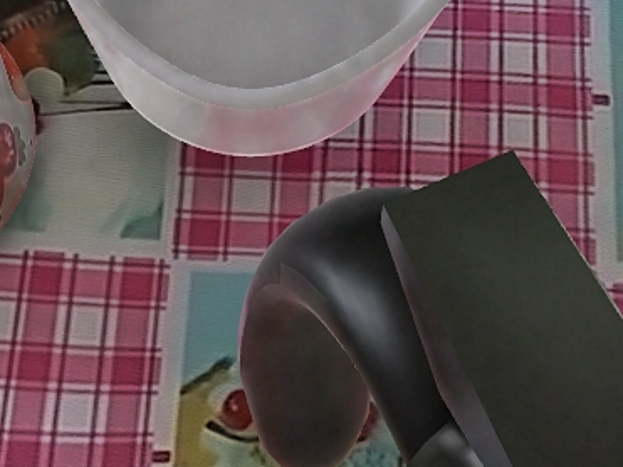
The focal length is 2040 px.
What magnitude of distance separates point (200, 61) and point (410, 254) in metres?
0.32

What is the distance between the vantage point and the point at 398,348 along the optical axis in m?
0.30

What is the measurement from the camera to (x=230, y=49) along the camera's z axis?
0.59 m

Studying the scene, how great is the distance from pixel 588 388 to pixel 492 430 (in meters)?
0.01

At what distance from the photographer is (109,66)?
0.56m

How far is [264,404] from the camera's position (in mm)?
402

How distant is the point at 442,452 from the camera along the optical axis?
27.7cm

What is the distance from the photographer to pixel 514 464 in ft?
0.87

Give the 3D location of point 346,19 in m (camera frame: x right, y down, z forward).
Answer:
(0.010, -0.063, 0.602)

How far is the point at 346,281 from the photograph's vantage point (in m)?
0.32

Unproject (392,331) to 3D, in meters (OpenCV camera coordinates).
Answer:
(0.012, 0.015, 0.306)

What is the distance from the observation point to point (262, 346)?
1.219 ft

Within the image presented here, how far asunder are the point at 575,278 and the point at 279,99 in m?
0.25

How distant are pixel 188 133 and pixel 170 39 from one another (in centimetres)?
4.2

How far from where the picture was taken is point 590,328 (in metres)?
0.27

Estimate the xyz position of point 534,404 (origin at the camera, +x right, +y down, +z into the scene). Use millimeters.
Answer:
(29, 22, 269)
